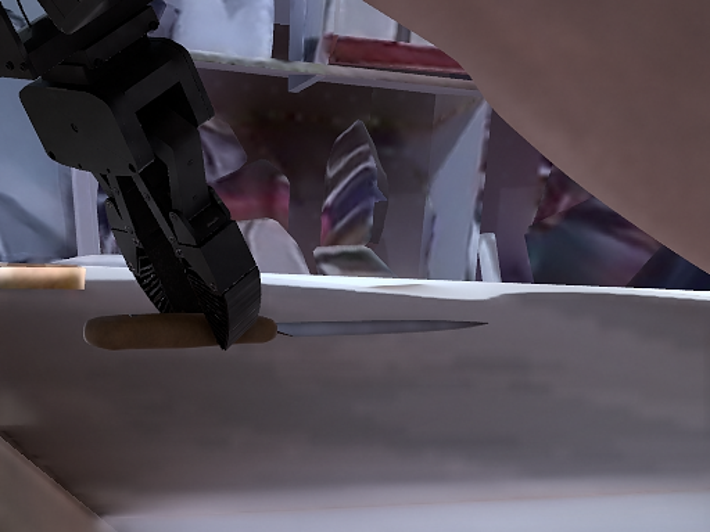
How far does the camera sit from the wooden batten at pixel (x=63, y=279)? The wooden batten at pixel (x=63, y=279) sits about 1217 mm away.
How far does the camera sit from the long knife at pixel (x=121, y=340)? The long knife at pixel (x=121, y=340) sits about 759 mm away.
How far does the camera sit from point (x=115, y=82)? Point (x=115, y=82) sits about 714 mm away.
How far does the camera sit from point (x=692, y=189)? Point (x=692, y=189) sits about 1404 mm away.
How far does the camera sit from point (x=222, y=408)? Point (x=222, y=408) sits about 821 mm away.
How far does the camera sit from point (x=86, y=0)? Point (x=86, y=0) sits about 636 mm away.
